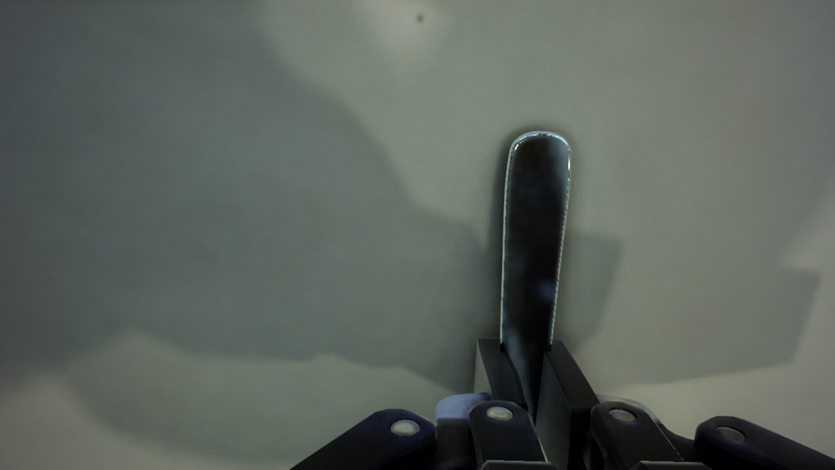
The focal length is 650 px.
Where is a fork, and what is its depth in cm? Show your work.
Location: (524, 234)
Edge pixels: (502, 275), (558, 280)
Size in pixels = sqrt((558 - 502)^2 + (280 - 275)^2) = 56 px
Actual size: about 1.3 cm
Depth = focal length * actual size / size in pixels = 650 * 1.3 / 56 = 15.1 cm
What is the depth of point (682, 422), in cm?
18.3
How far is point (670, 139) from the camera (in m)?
0.147
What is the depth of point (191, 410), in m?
0.181
